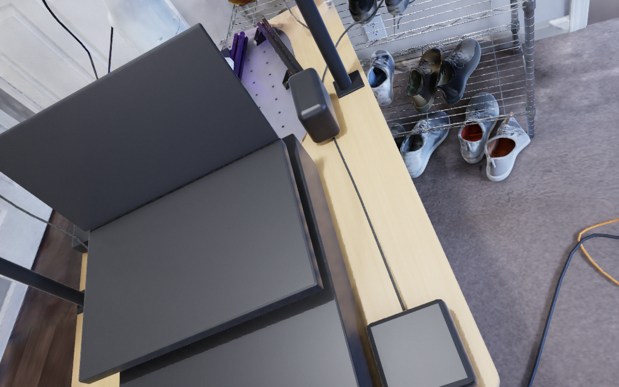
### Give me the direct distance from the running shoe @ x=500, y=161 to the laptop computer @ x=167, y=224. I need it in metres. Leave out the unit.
1.14

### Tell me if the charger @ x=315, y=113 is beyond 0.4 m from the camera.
yes

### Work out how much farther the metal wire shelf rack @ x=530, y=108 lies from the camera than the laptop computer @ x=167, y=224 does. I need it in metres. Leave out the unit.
0.73

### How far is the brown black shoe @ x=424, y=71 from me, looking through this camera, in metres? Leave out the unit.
1.59

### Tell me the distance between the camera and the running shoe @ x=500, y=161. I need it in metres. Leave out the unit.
1.48

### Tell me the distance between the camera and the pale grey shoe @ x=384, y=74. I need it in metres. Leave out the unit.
1.73

